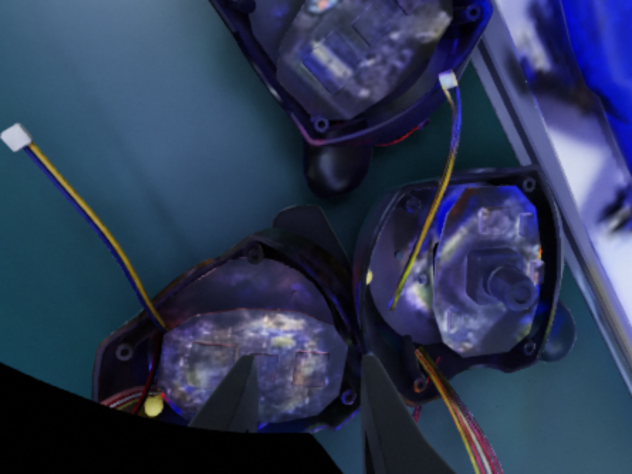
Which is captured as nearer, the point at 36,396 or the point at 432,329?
the point at 36,396

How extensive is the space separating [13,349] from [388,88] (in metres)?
0.166

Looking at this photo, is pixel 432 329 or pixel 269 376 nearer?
pixel 269 376

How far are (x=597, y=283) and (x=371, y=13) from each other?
0.153m

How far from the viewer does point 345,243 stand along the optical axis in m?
0.231

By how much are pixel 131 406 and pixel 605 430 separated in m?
0.215

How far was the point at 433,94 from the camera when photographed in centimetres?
19.3

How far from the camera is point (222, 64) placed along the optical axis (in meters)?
0.205

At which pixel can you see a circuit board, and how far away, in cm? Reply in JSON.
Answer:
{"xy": [369, 21], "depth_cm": 18.1}

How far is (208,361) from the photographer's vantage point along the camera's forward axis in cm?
20.0

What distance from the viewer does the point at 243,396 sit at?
11.0cm

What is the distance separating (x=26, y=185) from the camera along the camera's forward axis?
205 mm

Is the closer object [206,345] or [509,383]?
[206,345]

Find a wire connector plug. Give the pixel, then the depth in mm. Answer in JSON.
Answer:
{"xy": [20, 134], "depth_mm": 132}

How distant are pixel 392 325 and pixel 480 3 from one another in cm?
12.1

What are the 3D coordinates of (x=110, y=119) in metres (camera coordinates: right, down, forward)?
(-0.073, -0.042, 0.204)

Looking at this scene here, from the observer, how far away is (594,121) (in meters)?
0.224

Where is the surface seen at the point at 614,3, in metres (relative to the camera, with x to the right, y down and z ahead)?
(0.103, -0.081, 0.190)

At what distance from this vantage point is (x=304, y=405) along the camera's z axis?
213 millimetres
